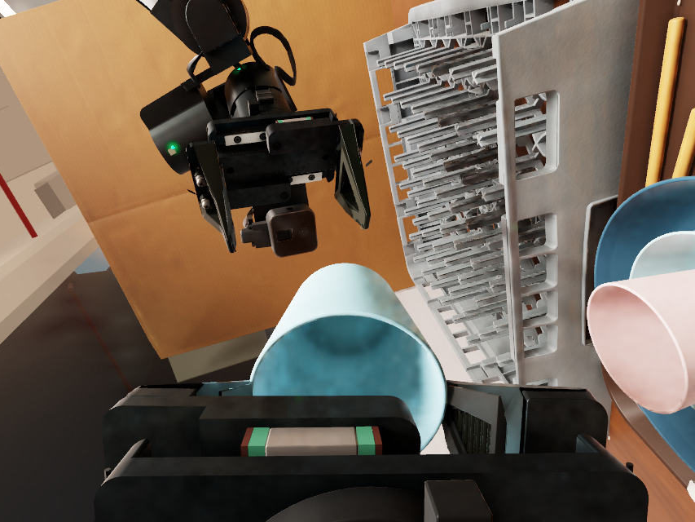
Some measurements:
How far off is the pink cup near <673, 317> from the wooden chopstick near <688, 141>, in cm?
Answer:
12.8 cm
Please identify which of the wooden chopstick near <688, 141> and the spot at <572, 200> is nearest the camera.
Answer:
the wooden chopstick near <688, 141>
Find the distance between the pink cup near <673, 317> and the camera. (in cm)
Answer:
22.0 cm
